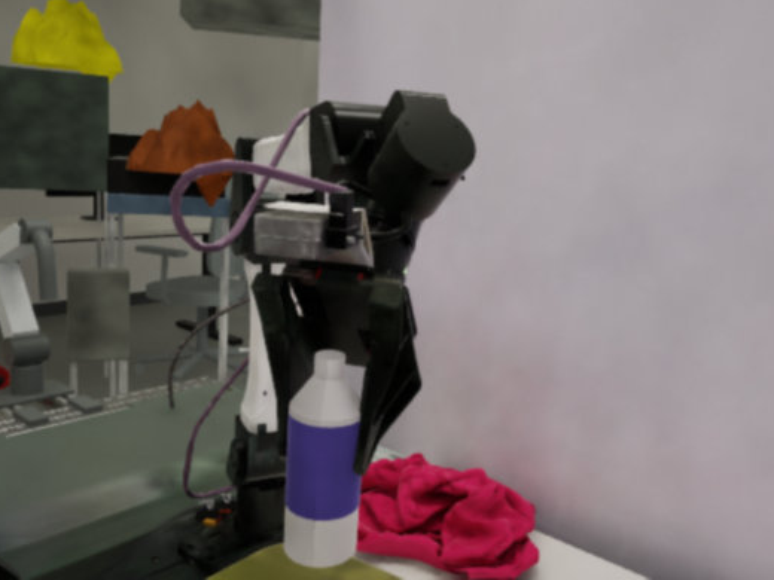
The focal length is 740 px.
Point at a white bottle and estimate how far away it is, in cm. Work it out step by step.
Location: (329, 493)
Opposite edges: (320, 567), (328, 349)
Apparent size = sqrt((328 - 320)**2 + (567 - 349)**2) = 218 px
Real size ~ 14.5 cm
Distance from the camera = focal length * real size / apparent size = 740 * 14.5 / 218 = 49.2 cm
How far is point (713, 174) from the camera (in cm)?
81.9
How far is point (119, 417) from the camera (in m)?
1.240
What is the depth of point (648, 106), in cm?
85.9
